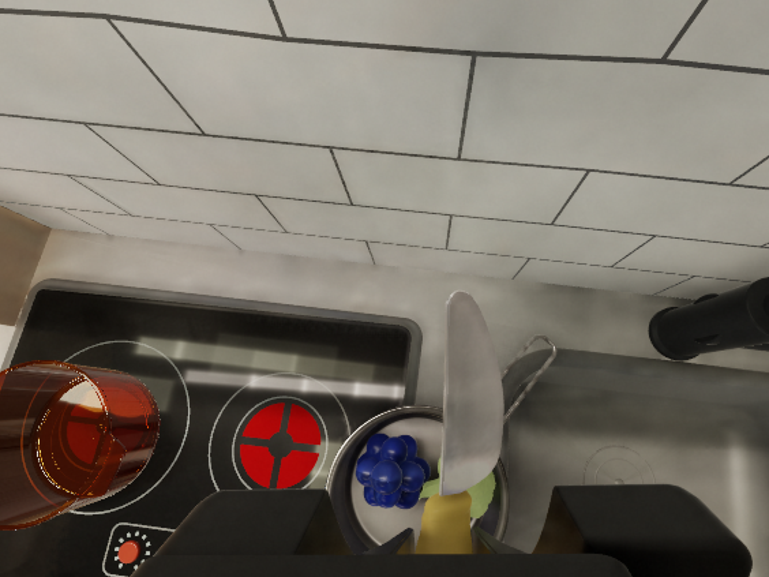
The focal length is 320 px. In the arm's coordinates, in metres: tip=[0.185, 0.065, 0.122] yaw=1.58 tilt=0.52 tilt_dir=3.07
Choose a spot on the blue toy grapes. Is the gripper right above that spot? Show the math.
Blue toy grapes: pixel (396, 457)
Going straight down, the gripper lands at: (436, 498)
Error right in the image ≈ -0.023 m
Error up in the image ≈ 0.029 m
Image right, in the arm's axes = (cos(yaw), sin(yaw)) = (cos(1.58), sin(1.58)) = (-0.009, 1.000)
Image up, in the arm's axes = (-sin(yaw), cos(yaw)) = (-1.000, -0.009)
Move = error right × image right + error up × image up = -0.023 × (-0.009, 1.000) + 0.029 × (-1.000, -0.009) = (-0.029, -0.023) m
New position = tip + move = (0.185, 0.065) + (-0.029, -0.023) = (0.156, 0.042) m
Distance to move = √((-0.029)² + (-0.023)²) = 0.037 m
Lined up (within 0.02 m)? 0.037 ≥ 0.02, so no
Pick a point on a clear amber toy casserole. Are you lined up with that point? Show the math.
Clear amber toy casserole: pixel (87, 430)
Going straight down, the gripper lands at: (436, 498)
Error right in the image ≈ -0.221 m
Error up in the image ≈ 0.046 m
Image right, in the arm's axes = (cos(yaw), sin(yaw)) = (cos(1.58), sin(1.58)) = (-0.009, 1.000)
Image up, in the arm's axes = (-sin(yaw), cos(yaw)) = (-1.000, -0.009)
Move = error right × image right + error up × image up = -0.221 × (-0.009, 1.000) + 0.046 × (-1.000, -0.009) = (-0.044, -0.221) m
New position = tip + move = (0.185, 0.065) + (-0.044, -0.221) = (0.141, -0.156) m
Distance to move = √((-0.044)² + (-0.221)²) = 0.225 m
Lined up (within 0.02 m)? 0.225 ≥ 0.02, so no
